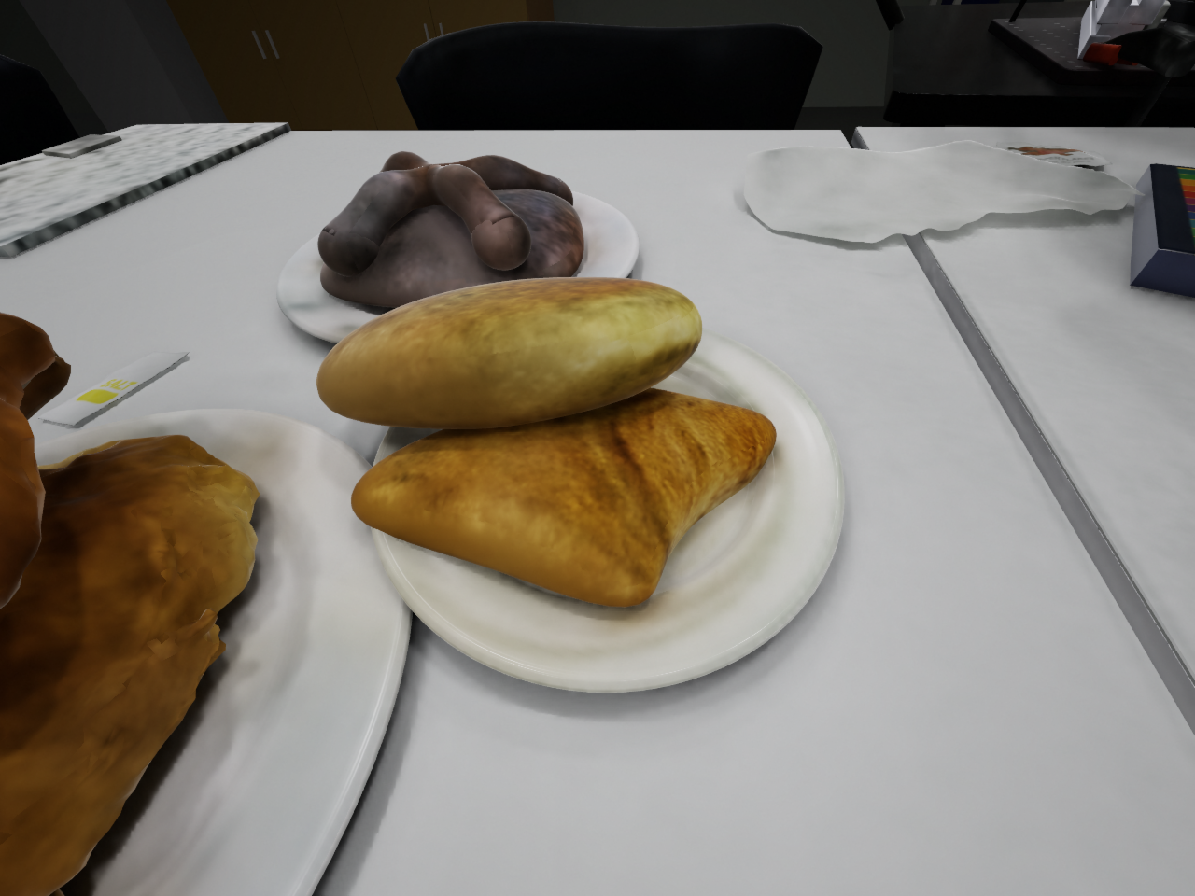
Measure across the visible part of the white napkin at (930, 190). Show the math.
Real size ≈ 21.9 cm
Opposite edges: (745, 197), (1126, 183)
Size in the image = √((1126 − 745)² + (197 − 183)²) = 381 px
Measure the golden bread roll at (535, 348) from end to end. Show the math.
Real size ≈ 10.5 cm
Opposite edges: (316, 380), (701, 325)
Size in the image = √((701 − 316)² + (380 − 325)²) = 389 px
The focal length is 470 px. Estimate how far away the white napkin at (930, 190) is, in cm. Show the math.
Depth = focal length × real size ÷ size in the image = 470 × 21.9 ÷ 381 = 27.0 cm
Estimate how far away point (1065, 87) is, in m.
0.452
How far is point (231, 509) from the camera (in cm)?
12.4
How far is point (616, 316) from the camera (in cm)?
11.4
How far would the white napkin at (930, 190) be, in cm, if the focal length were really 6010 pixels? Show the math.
Depth = focal length × real size ÷ size in the image = 6010 × 21.9 ÷ 381 = 345.5 cm
